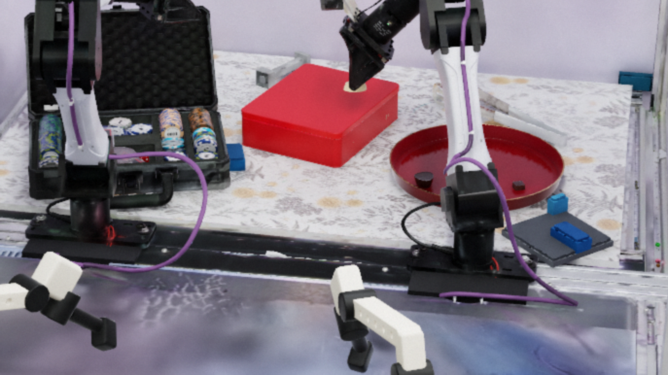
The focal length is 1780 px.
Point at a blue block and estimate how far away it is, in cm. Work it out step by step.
Position in the image: (640, 82)
Edge pixels: (618, 80), (651, 82)
Size in the image = √((651 - 618)² + (82 - 80)²) = 33 px
Physical size ≈ 6.3 cm
Depth = focal length × physical size / size in the image = 1780 × 6.3 / 33 = 339.8 cm
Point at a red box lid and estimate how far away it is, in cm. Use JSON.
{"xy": [322, 101], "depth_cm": 318.0}
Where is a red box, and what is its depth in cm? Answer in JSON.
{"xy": [334, 155], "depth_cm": 308.3}
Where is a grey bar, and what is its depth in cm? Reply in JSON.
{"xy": [263, 77], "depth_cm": 338.2}
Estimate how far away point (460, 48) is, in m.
2.740
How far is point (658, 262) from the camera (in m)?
2.925
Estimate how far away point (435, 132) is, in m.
3.188
